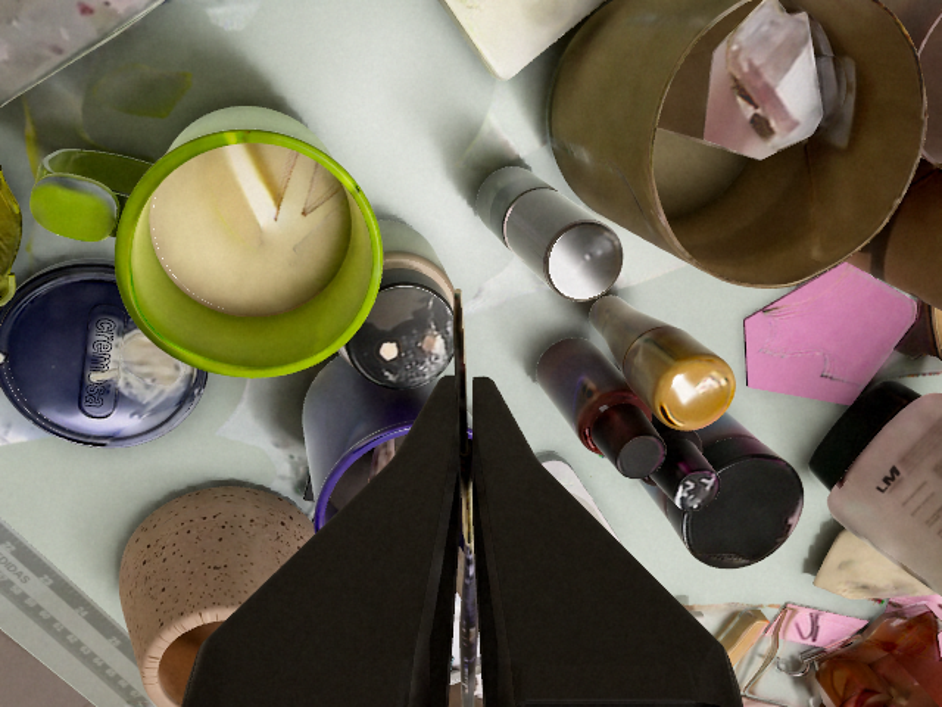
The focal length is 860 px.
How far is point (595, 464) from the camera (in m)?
0.47
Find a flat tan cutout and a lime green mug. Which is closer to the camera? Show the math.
Flat tan cutout: at (751, 623), depth ~ 53.9 cm
Lime green mug: at (227, 249), depth ~ 33.6 cm
Depths: 33.6 < 53.9
Closer: lime green mug
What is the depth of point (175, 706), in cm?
38.2
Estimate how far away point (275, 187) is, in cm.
33.1
